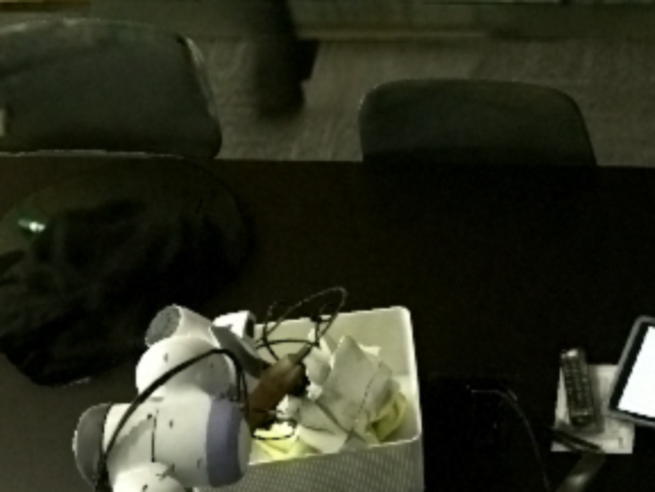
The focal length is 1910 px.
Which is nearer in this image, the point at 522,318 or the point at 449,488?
the point at 449,488

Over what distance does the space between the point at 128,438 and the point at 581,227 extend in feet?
4.457

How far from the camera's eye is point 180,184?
11.948ft

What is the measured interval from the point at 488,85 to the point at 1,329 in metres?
1.007

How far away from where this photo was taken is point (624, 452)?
122.39 inches

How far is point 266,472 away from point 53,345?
0.596m

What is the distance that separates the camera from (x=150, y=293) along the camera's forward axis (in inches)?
136.32

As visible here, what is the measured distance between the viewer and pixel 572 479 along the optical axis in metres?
2.450

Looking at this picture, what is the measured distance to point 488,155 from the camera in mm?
3703

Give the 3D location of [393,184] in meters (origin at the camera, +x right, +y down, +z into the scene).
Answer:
(0.125, -0.116, 3.640)

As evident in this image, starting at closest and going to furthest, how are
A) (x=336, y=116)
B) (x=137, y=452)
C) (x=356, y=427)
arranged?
(x=137, y=452)
(x=356, y=427)
(x=336, y=116)

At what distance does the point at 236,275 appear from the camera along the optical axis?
353.2cm

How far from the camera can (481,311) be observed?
11.080 ft

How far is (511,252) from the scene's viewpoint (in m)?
3.468

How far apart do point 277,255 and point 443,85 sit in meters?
0.451

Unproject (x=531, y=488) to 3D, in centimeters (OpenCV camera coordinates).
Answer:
(33.1, 39.4, 308.9)

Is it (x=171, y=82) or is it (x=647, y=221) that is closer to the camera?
(x=647, y=221)
